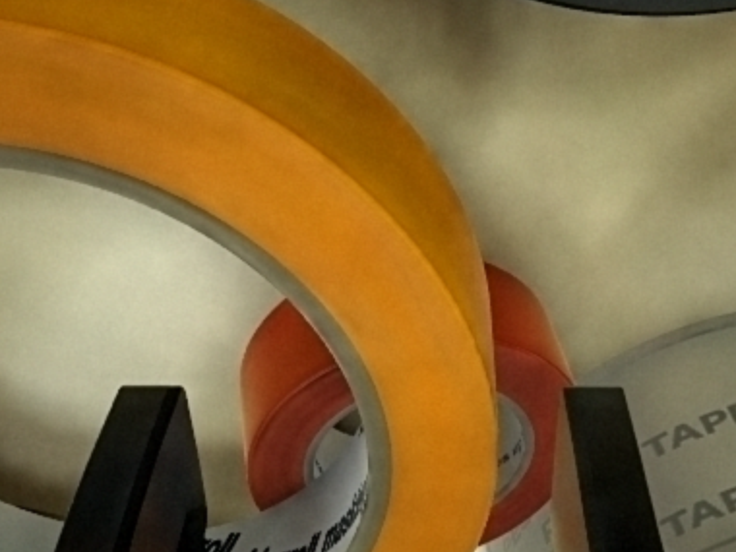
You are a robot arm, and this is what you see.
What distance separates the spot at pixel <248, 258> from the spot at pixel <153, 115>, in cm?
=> 1.7 centimeters
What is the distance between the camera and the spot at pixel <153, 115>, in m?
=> 0.096 meters
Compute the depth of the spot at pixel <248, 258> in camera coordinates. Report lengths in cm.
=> 10.4 centimeters
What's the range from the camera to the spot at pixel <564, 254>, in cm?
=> 16.1 centimeters
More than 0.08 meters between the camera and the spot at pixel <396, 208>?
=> yep
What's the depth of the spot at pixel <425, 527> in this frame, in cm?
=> 12.2 centimeters
